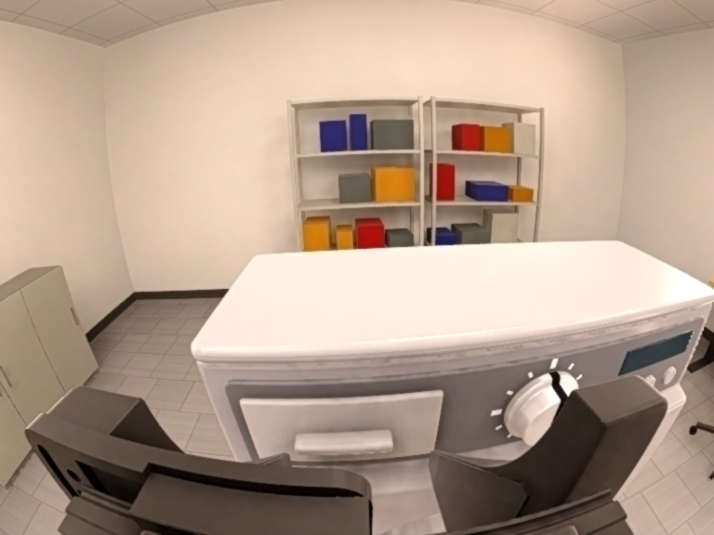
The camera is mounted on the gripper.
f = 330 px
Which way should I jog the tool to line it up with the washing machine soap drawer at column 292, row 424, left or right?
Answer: left
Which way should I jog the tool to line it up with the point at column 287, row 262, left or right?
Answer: left
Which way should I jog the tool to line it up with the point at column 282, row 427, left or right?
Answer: left
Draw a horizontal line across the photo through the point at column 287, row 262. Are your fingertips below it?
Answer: yes
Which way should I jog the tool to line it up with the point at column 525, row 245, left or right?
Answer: right
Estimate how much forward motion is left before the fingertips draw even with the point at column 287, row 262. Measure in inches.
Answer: 5
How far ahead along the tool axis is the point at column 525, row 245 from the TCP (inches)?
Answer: 6
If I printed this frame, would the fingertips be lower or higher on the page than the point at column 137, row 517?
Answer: higher
